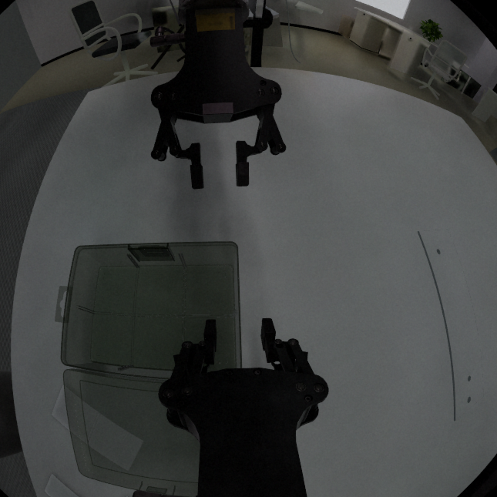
- right shift needed to reach the point at (212, 72)?
- no
- How far sideways must you move the gripper to be aligned with the point at (231, 20)?
- left by 4 mm
- What's the approach-axis offset to the point at (212, 72) from the fingertips?
- roughly 30 mm
- Tell me whether the point at (212, 72) is above or below the gripper axis in the wrist view, and how far.
- up by 185 mm
- Across and up/down, how far is the point at (226, 10) from where the TCP is pointing?
- left by 8 mm and up by 246 mm
- How far back from the lens is the point at (231, 20)?
- roughly 113 mm
- Along the tool's pointing axis, how far past the tip is the point at (226, 10)?
- roughly 36 mm
